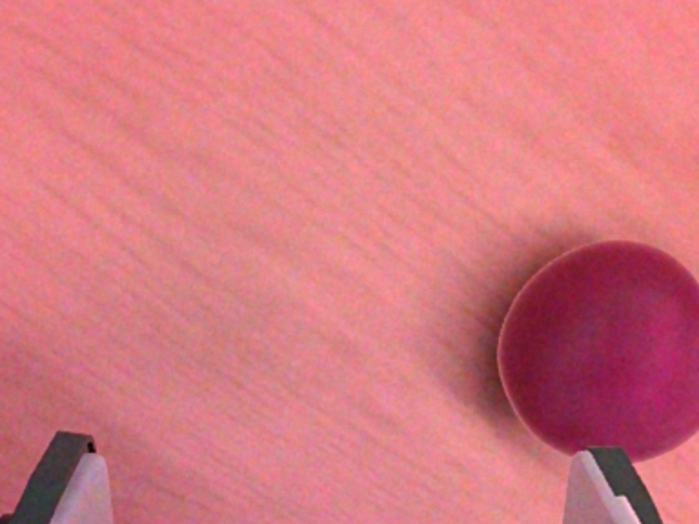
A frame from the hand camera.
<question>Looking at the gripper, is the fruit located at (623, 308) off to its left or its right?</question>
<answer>right</answer>
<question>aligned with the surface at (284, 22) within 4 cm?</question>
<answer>no</answer>
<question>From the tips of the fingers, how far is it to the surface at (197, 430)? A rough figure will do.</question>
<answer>around 10 cm</answer>
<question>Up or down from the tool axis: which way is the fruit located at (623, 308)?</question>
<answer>up</answer>
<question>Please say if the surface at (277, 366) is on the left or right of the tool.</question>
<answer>left</answer>
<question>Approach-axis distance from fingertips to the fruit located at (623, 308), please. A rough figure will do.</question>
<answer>around 5 cm</answer>
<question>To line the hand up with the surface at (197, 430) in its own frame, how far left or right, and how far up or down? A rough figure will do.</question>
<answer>4 cm left and 3 cm down</answer>
